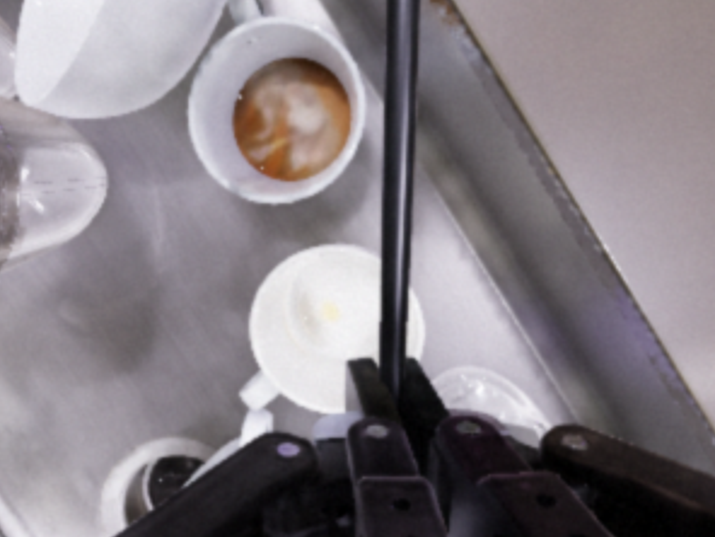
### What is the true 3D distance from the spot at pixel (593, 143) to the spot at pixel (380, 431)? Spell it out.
One hundred nineteen millimetres

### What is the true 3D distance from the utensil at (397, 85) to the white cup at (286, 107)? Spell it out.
Two hundred thirty-three millimetres

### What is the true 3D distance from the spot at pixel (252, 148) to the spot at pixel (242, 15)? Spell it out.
Seventy-nine millimetres

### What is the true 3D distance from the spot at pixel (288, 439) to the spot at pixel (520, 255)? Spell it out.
Two hundred forty-eight millimetres

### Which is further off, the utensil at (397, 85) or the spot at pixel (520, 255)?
The spot at pixel (520, 255)

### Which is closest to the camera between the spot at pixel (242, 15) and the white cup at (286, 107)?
The spot at pixel (242, 15)

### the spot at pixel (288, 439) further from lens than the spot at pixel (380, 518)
Yes

